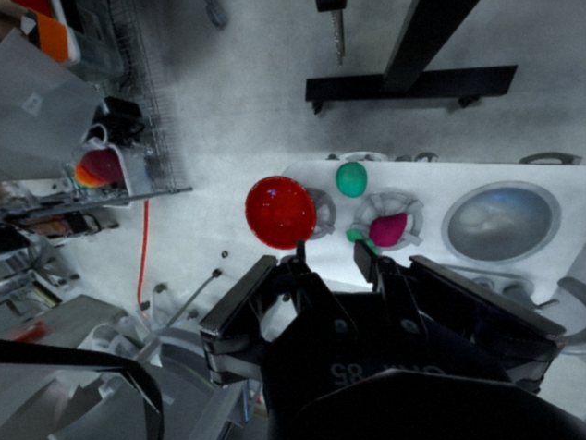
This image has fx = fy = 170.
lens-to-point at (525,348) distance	0.06 metres
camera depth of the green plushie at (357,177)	0.32 metres
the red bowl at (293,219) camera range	0.41 metres
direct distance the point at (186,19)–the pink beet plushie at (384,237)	1.22 metres
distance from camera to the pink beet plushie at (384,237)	0.32 metres
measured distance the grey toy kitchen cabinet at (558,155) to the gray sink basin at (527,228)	0.21 metres
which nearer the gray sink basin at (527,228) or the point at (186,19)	The gray sink basin at (527,228)
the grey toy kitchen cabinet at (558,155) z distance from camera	0.38 metres
